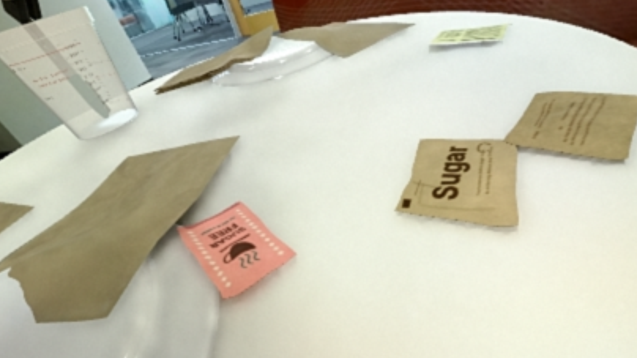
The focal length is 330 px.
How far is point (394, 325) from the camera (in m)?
0.11
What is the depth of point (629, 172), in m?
0.14
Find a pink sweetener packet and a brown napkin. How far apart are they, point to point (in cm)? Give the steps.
Pink sweetener packet: at (248, 242), depth ≈ 15.7 cm
Brown napkin: at (78, 276), depth ≈ 14.9 cm
Difference in the image plane ≈ 7.7 cm
Depth difference = 15.7 - 14.9 = 0.8 cm
Straight-line distance = sqrt(difference in the image plane^2 + depth difference^2) = sqrt(7.7^2 + 0.8^2) = 7.7 cm
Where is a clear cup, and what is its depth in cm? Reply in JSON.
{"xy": [76, 55], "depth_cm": 30.5}
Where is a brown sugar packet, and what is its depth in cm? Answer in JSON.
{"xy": [434, 191], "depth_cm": 15.2}
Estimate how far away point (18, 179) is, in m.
0.31
